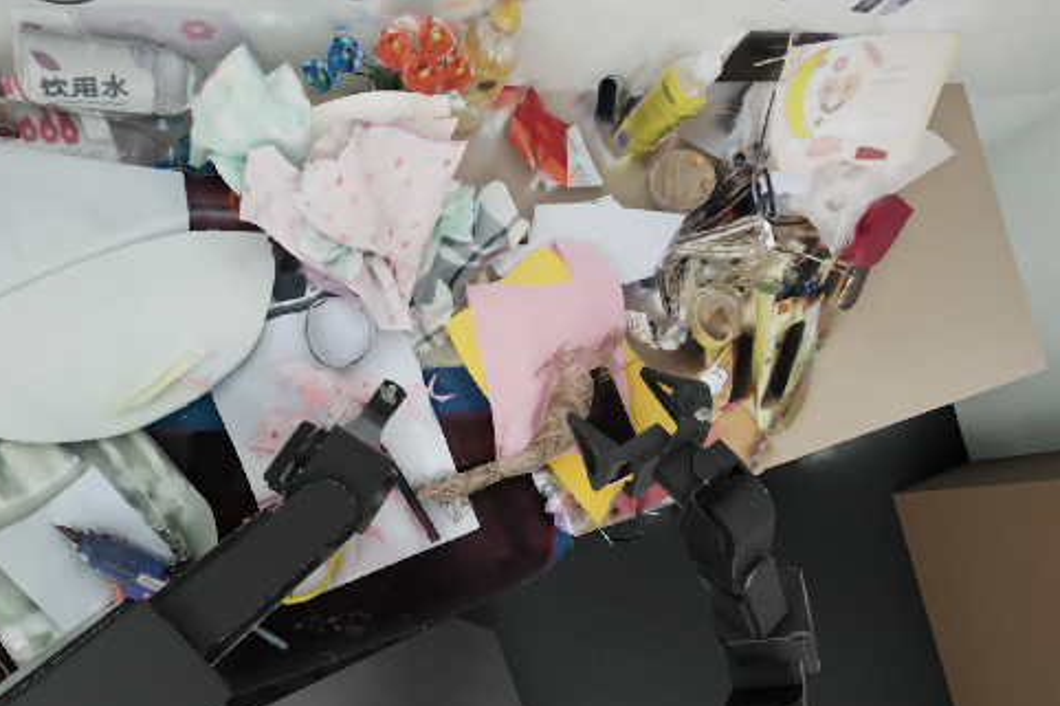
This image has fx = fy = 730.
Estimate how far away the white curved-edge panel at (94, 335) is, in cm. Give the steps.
True span ≈ 16.3 cm
Edges: (67, 268), (132, 430)
Span in pixels = sqrt((132 - 67)^2 + (430 - 268)^2) = 175 px
Distance = focal length * true span / span in pixels = 730 * 16.3 / 175 = 68.0 cm
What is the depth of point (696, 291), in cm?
109.3
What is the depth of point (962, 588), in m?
2.157
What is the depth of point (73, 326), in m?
0.687
